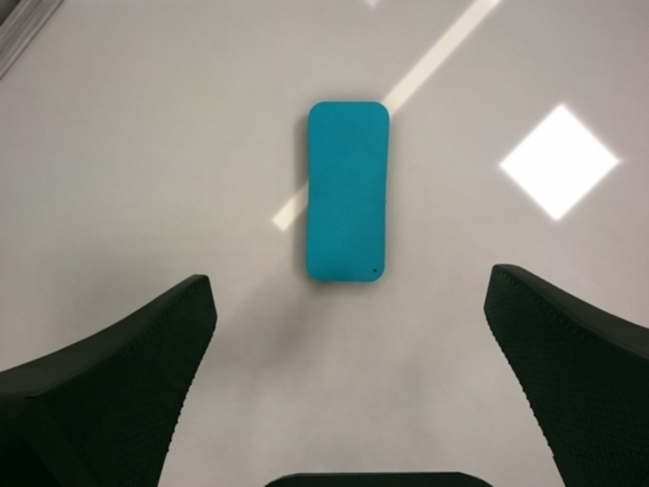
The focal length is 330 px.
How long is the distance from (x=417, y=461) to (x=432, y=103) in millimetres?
243

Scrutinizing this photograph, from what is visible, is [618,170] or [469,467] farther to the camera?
[469,467]

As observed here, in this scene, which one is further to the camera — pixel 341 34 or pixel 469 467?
pixel 469 467

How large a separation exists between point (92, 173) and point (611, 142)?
340 mm

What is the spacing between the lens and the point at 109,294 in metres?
0.229

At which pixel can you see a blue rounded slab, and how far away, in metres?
(335,156), 0.196 metres

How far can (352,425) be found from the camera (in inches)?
9.00

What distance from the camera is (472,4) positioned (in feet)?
0.660

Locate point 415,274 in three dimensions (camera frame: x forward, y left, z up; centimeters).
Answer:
(21.7, -6.1, -2.1)

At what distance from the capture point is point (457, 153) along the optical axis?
0.686 feet

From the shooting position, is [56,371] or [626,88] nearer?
[56,371]

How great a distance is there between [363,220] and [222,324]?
0.121 m

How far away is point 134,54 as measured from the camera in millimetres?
214

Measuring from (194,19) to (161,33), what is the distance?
0.078 feet

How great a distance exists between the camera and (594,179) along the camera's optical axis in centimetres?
20.6

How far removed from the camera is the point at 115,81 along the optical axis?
0.216m

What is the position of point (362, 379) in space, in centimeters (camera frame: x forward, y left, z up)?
(22.5, -2.6, -9.4)

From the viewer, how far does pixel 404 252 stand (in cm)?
21.6
